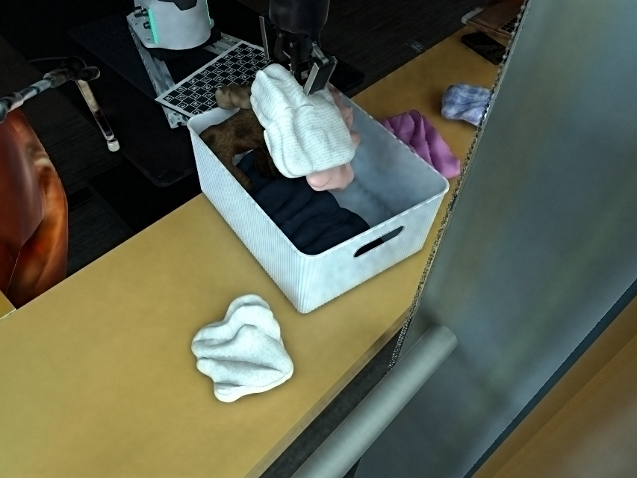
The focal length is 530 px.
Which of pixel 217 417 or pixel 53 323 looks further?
pixel 53 323

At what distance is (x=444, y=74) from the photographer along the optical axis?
1353 mm

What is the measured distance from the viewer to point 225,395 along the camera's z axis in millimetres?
732

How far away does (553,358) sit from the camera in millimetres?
551

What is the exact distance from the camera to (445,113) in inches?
47.70

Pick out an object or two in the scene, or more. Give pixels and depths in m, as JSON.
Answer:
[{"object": "small white cloth", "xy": [254, 357], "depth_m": 0.759}, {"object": "black slab", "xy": [493, 50], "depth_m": 1.414}, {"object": "white plastic storage basket", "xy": [406, 214], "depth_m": 0.814}, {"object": "white knit cloth", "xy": [309, 119], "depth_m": 0.737}]

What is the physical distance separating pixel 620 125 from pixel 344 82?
3.152 feet

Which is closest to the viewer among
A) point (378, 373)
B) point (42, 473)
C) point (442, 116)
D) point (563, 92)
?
point (563, 92)

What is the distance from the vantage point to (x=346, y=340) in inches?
32.73

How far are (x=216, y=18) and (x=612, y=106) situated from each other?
1302 mm

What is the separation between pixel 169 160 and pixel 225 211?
0.659ft

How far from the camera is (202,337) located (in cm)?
79.7

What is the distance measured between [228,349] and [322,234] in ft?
0.882

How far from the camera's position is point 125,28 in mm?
1376

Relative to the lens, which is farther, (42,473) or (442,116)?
(442,116)

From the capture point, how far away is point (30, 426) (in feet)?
2.330

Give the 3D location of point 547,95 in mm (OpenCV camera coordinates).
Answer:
(172, -108, 404)

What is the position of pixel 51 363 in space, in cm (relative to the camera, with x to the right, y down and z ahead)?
(-39.8, 18.6, 77.3)
